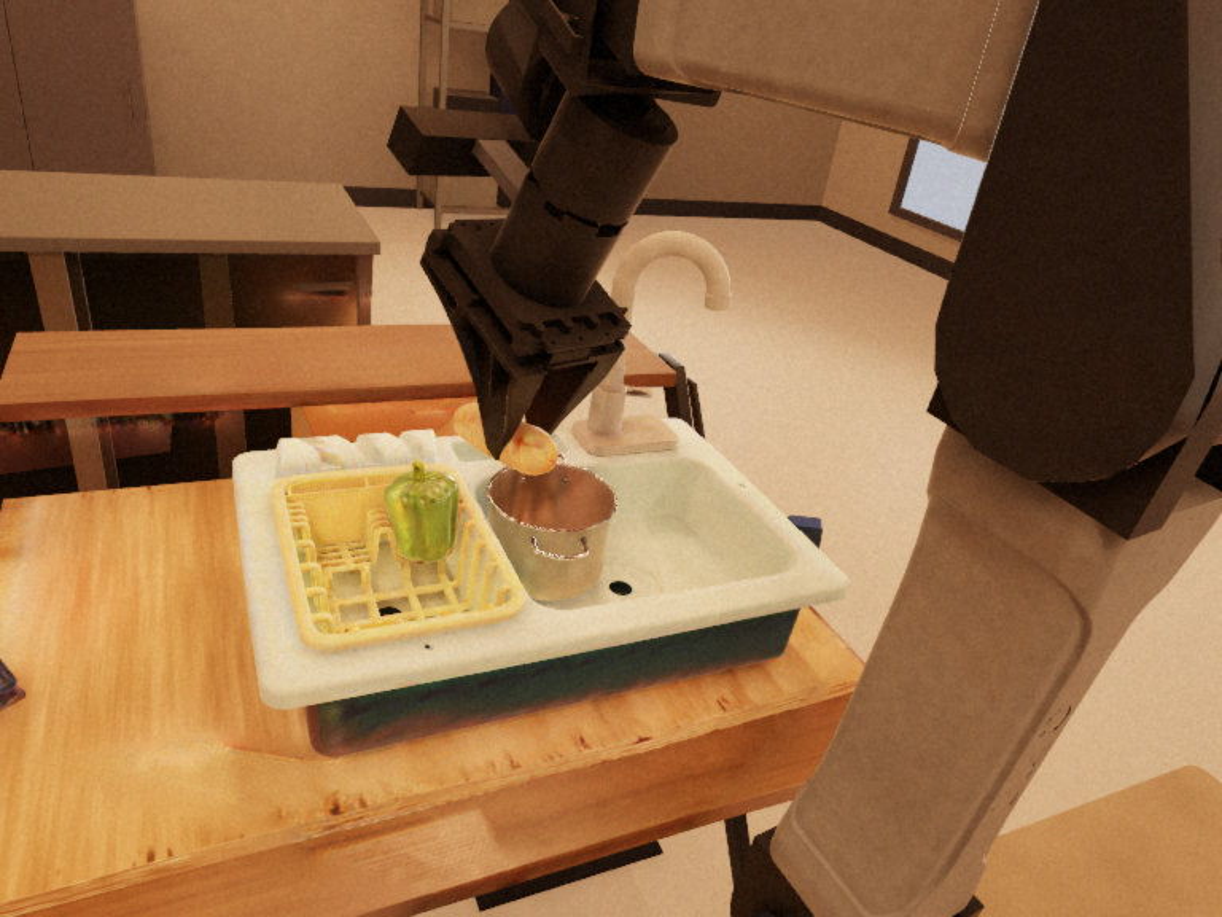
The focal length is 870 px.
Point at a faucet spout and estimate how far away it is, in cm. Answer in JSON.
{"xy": [694, 247], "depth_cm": 65.8}
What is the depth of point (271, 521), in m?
0.57
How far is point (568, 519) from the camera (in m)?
0.70
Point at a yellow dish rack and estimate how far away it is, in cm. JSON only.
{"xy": [349, 510], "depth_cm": 61.2}
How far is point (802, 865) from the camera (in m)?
0.32
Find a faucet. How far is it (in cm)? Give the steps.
Position in the image: (643, 440)
Edges: (576, 439), (674, 431)
Size in pixels = √((674 - 576)² + (439 - 431)²) = 98 px
Physical size ≈ 8.8 cm
Distance = focal length · physical size / size in pixels = 870 · 8.8 / 98 = 78.1 cm
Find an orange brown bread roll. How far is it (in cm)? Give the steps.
Position in the image: (524, 457)
Edges: (510, 440), (556, 463)
Size in pixels = √((556 - 510)² + (463 - 440)²) = 51 px
Physical size ≈ 2.9 cm
Distance = focal length · physical size / size in pixels = 870 · 2.9 / 51 = 49.5 cm
